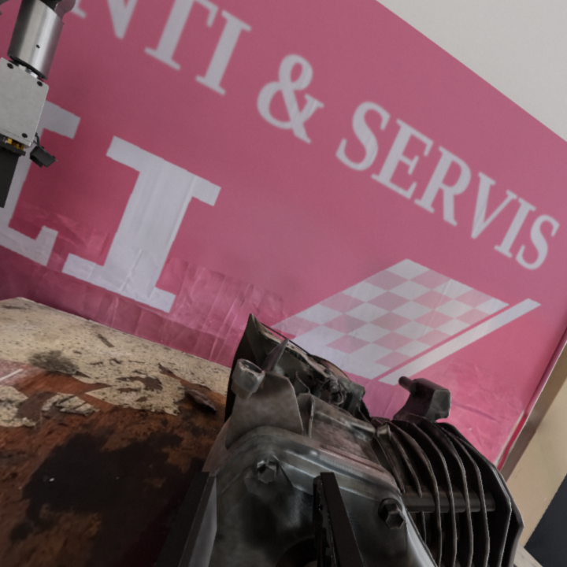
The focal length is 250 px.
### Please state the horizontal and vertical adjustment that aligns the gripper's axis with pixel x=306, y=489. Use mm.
Right: 23 mm, then down: 19 mm

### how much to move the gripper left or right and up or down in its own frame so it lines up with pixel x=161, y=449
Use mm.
Left: 140 mm, then down: 115 mm

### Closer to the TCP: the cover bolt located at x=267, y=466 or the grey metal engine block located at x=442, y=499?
The cover bolt

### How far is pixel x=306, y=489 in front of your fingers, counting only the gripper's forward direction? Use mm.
28 mm

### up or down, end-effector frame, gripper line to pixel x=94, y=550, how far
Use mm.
Down: 115 mm

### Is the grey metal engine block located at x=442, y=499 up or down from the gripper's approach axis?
Down

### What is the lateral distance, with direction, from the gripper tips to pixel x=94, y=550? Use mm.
Left: 140 mm

